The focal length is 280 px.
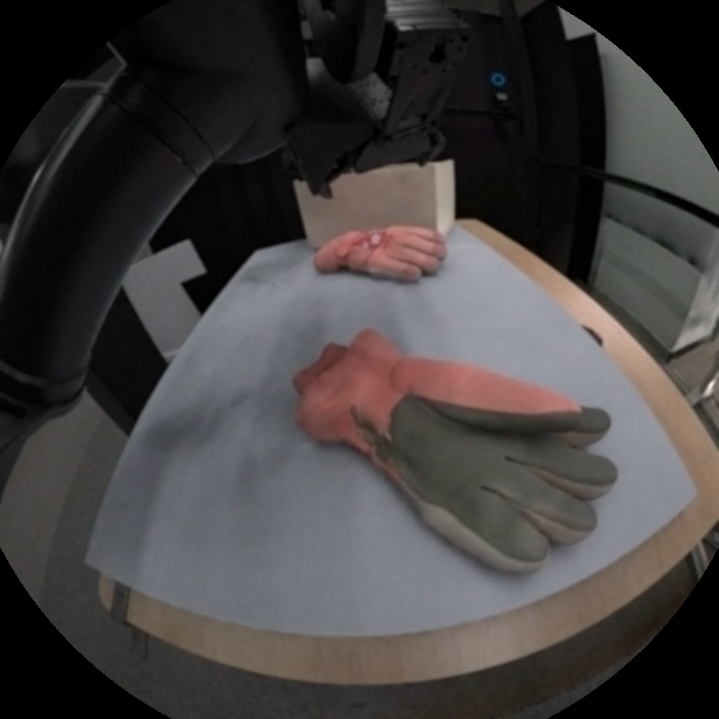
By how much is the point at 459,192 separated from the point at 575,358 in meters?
1.301

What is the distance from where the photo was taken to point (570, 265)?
1435 mm

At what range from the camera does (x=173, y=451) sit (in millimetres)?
202

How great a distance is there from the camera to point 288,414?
0.718 feet

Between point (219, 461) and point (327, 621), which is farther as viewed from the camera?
point (219, 461)

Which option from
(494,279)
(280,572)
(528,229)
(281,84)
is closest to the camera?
(281,84)

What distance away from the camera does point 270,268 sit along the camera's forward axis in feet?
1.697

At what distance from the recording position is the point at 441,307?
0.301 m

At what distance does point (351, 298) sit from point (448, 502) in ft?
0.914

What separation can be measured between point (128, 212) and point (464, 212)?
1.506m

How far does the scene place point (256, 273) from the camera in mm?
508

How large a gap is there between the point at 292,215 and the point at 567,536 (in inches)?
57.36

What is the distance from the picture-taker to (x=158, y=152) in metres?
0.064

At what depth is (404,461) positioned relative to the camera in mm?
142

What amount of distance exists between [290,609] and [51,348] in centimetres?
17.6

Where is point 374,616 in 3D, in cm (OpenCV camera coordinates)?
(0.8, 13.1, 10.0)

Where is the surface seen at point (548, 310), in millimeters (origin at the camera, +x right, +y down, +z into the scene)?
(216, -56, 266)

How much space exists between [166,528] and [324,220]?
20.95 inches

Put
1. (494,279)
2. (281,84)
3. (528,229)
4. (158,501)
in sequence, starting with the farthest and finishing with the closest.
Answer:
(528,229) > (494,279) > (158,501) > (281,84)

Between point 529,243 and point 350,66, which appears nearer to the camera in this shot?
point 350,66

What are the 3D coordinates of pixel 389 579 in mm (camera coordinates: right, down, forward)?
(16, 116, 115)

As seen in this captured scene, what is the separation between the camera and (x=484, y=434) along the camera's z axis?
0.140 m

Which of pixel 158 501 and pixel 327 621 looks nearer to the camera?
pixel 327 621
